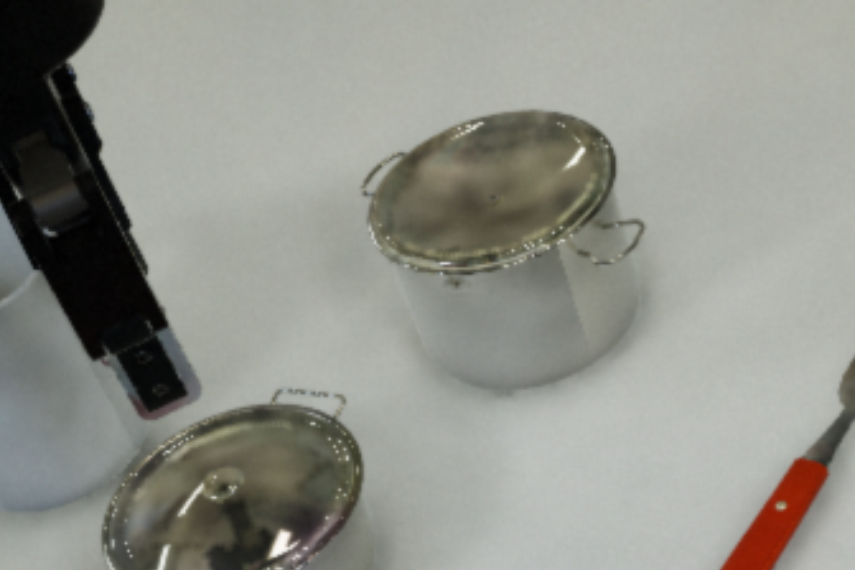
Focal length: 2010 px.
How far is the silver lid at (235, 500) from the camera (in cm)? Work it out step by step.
Physical span ≈ 9.1 cm
Edges: (114, 561), (346, 445)
Span in the image = sqrt((346 - 114)^2 + (561 - 445)^2) = 259 px
Distance from the camera = focal length * physical span / span in the image = 2010 * 9.1 / 259 = 70.6 cm
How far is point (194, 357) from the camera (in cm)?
85.4
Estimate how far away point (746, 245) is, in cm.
82.1
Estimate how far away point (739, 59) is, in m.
0.915
